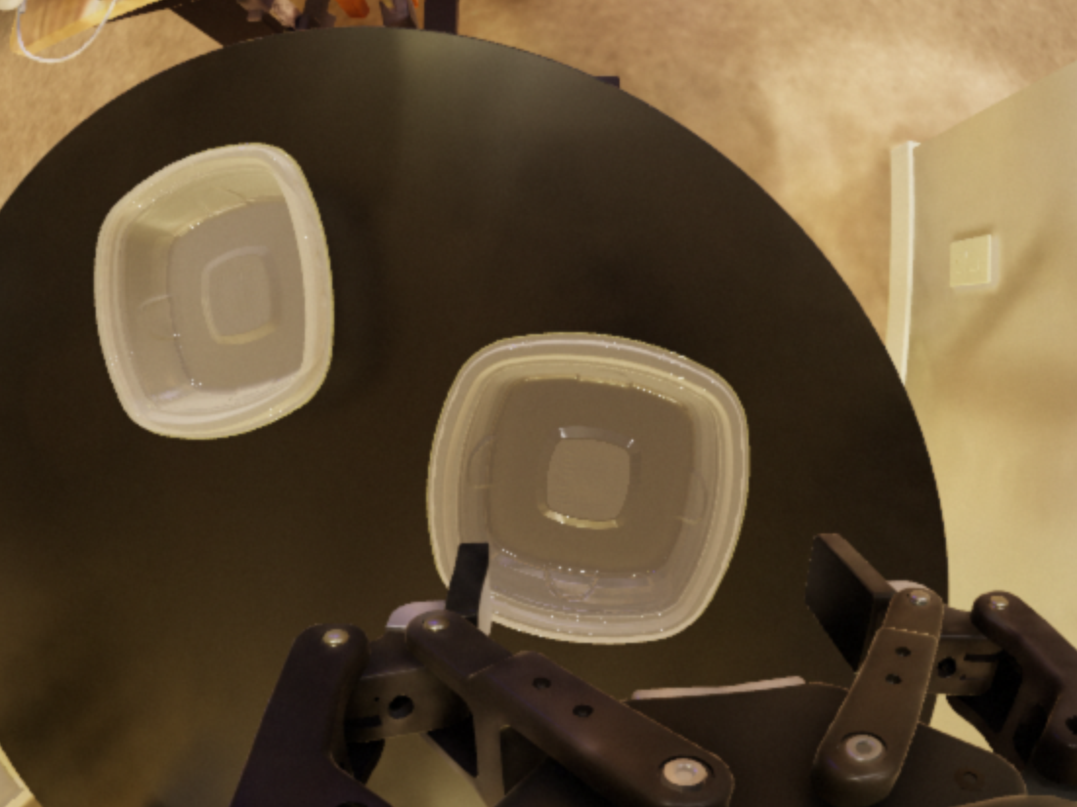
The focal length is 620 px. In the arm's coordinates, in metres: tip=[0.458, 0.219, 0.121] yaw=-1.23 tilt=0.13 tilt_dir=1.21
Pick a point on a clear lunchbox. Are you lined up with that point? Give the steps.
Clear lunchbox: at (196, 309)
Where the gripper would land: (619, 431)
Gap right in the image ~ -0.292 m
Gap up in the image ~ 0.084 m
Image right, in the arm's axes = (cos(yaw), sin(yaw)) = (cos(-1.23), sin(-1.23)) = (0.334, -0.942)
Image up, in the arm's axes = (-sin(yaw), cos(yaw)) = (0.942, 0.334)
Move = gap right * image right + gap up * image up = -0.292 * (0.334, -0.942) + 0.084 * (0.942, 0.334) = (-0.018, 0.303) m
Target = tip + move = (0.458, 0.219) + (-0.018, 0.303) = (0.440, 0.522) m
Distance to move = sqrt((-0.018)**2 + 0.303**2) = 0.304 m
Lined up (within 0.02 m)? 0.304 >= 0.02, so no
